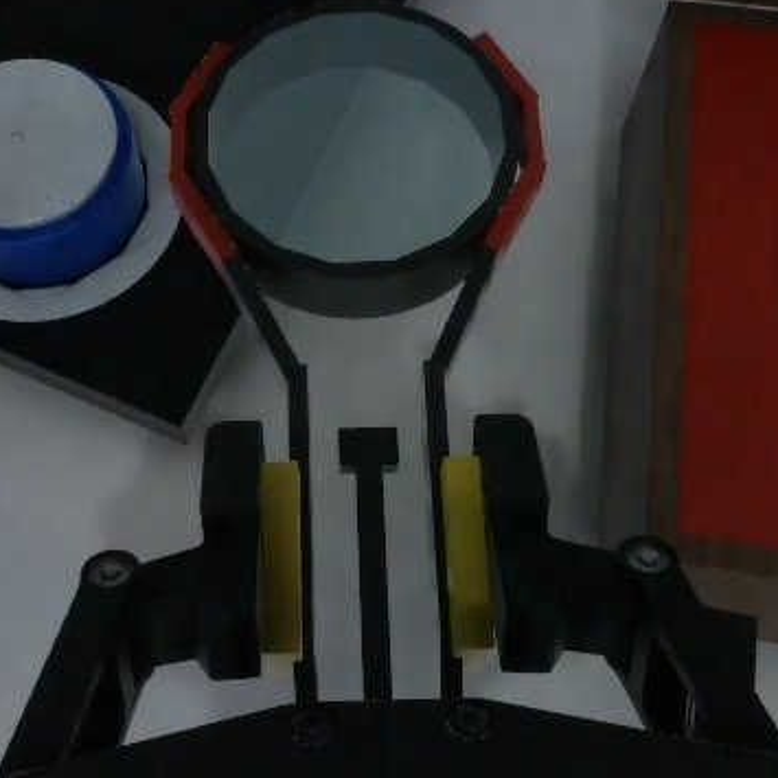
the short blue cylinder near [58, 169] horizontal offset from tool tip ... Left 5.8 cm.
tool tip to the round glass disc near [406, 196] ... 4.8 cm.
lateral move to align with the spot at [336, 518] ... Left 0.3 cm.
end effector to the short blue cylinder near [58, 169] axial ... 8.6 cm.
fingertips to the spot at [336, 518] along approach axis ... 5.0 cm.
